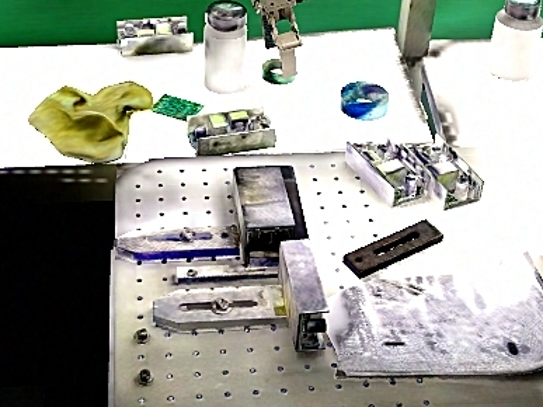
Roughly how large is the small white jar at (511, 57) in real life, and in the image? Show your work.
True size: about 9.3 cm
Endpoints: (507, 81), (519, 19)
Apparent size = sqrt((519 - 507)^2 + (81 - 19)^2) = 63 px
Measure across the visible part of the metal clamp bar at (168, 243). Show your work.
True size: about 12.9 cm
Endpoints: (113, 246), (238, 240)
Apparent size = sqrt((238 - 113)^2 + (246 - 240)^2) = 125 px
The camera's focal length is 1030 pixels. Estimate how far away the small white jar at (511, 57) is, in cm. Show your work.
Distance from the camera = focal length * true size / apparent size = 1030 * 9.3 / 63 = 152.0 cm
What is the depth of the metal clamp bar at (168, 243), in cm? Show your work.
Distance from the camera = focal length * true size / apparent size = 1030 * 12.9 / 125 = 106.3 cm
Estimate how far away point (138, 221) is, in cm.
110.7
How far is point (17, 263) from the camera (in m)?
2.13
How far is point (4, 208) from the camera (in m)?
2.27
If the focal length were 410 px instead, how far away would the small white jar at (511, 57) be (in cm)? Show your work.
Distance from the camera = focal length * true size / apparent size = 410 * 9.3 / 63 = 60.5 cm
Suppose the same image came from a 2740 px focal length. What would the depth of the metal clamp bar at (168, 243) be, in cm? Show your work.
Distance from the camera = focal length * true size / apparent size = 2740 * 12.9 / 125 = 282.8 cm
